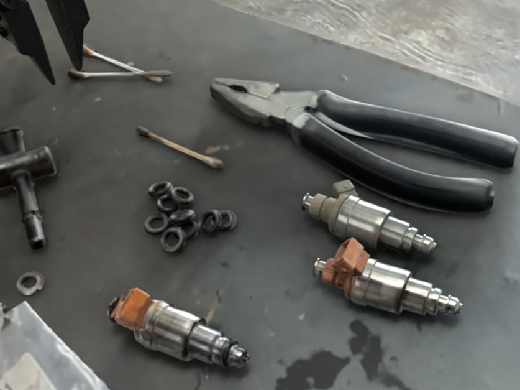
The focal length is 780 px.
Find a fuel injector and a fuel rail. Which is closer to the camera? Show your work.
Fuel injector: at (376, 284), depth ≈ 39.0 cm
Fuel rail: at (15, 155), depth ≈ 46.3 cm
Compare the depths: 39.0 < 46.3
Closer: fuel injector
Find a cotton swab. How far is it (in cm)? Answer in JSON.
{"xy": [212, 163], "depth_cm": 47.2}
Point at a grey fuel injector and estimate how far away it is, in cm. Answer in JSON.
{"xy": [393, 236], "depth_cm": 41.3}
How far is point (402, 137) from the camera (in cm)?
47.0
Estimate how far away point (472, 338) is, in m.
0.392
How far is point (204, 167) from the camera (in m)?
0.477
